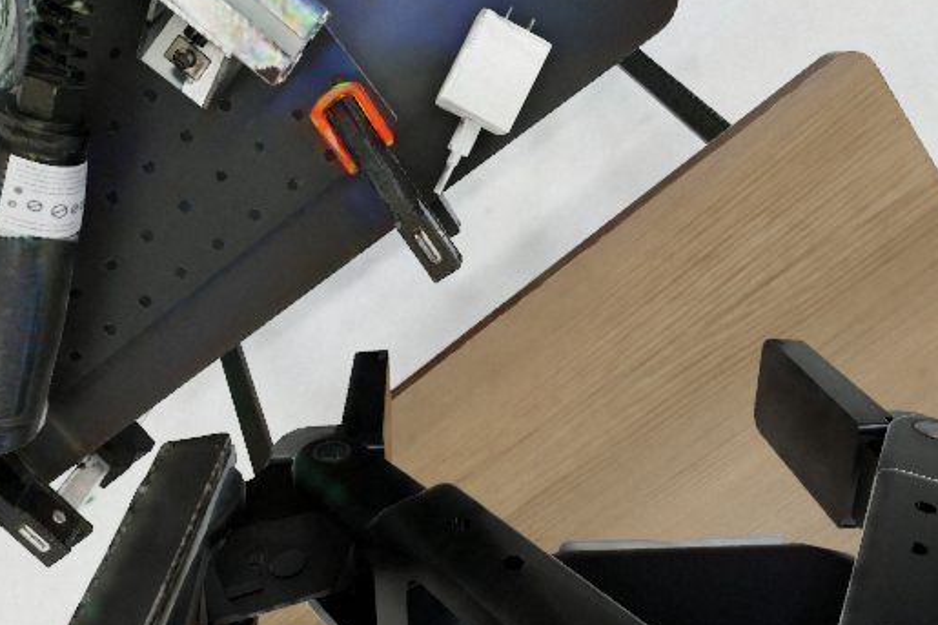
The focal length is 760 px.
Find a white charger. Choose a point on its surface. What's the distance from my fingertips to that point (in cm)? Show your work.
Where the fingertips would meet: at (565, 364), depth ~ 17.3 cm
White charger: at (474, 82), depth ~ 36.1 cm
Forward = object depth - fingertip depth = 36.1 - 17.3 = 18.8 cm
Right of the fingertips ~ -1.6 cm
Down from the fingertips ~ -11.0 cm
Total distance = sqrt(forward**2 + right**2 + down**2) = sqrt(18.8**2 + (-1.6)**2 + (-11.0)**2) = 21.8 cm
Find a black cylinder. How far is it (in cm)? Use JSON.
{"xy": [11, 301], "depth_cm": 34.1}
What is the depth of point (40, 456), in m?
0.434
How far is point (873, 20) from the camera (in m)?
1.102
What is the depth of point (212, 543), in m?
0.099
